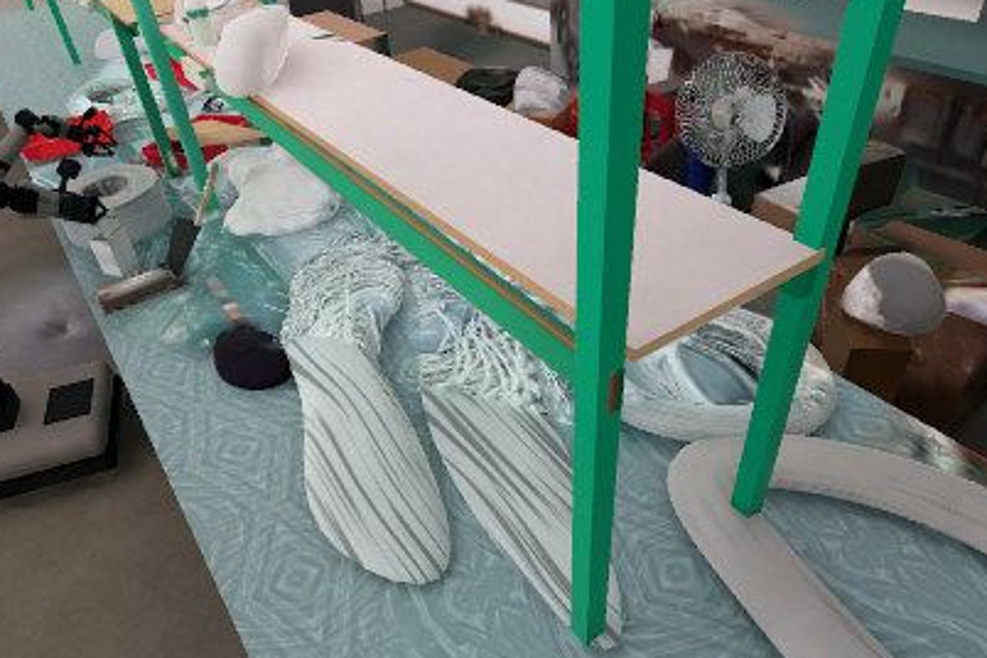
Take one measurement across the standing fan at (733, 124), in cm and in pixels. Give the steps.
Real size ≈ 35.7 cm
Edges: (680, 85), (768, 151)
Size in the image = √((768 - 680)² + (151 - 85)²) = 110 px
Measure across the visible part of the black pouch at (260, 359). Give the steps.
Real size ≈ 18.0 cm
Edges: (213, 359), (289, 359)
Size in the image = 289 - 213 = 76 px
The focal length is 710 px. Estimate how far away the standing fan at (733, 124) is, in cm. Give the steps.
Depth = focal length · real size / size in the image = 710 · 35.7 / 110 = 230.4 cm
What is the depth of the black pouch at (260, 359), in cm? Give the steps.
Depth = focal length · real size / size in the image = 710 · 18.0 / 76 = 168.2 cm
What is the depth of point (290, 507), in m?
1.313
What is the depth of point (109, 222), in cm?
194.7
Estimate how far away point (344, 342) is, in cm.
157.1
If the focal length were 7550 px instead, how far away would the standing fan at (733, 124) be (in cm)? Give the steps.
Depth = focal length · real size / size in the image = 7550 · 35.7 / 110 = 2450.3 cm
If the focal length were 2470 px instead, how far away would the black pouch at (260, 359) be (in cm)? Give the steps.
Depth = focal length · real size / size in the image = 2470 · 18.0 / 76 = 585.0 cm
